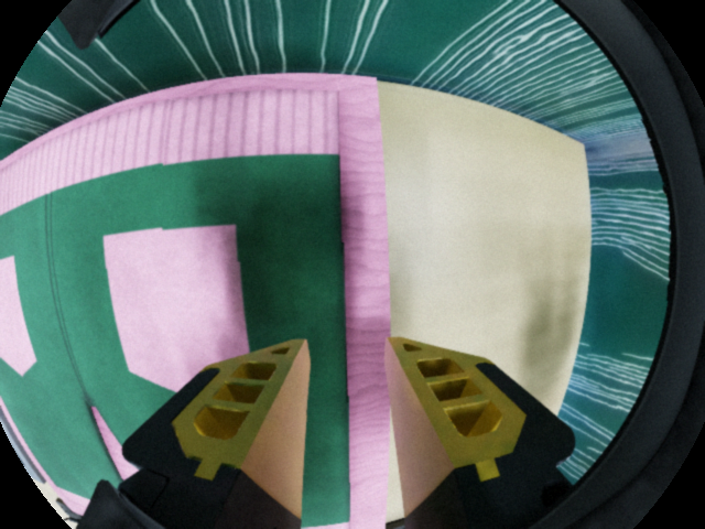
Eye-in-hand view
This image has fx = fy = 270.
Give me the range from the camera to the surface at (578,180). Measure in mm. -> ~249 mm
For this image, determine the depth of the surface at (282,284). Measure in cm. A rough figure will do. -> ~11 cm
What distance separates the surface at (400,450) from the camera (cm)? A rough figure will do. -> ~7 cm
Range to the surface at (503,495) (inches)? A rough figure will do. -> ~1 in
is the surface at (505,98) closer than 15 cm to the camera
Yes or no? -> No
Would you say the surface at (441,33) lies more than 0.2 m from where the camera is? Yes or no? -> No
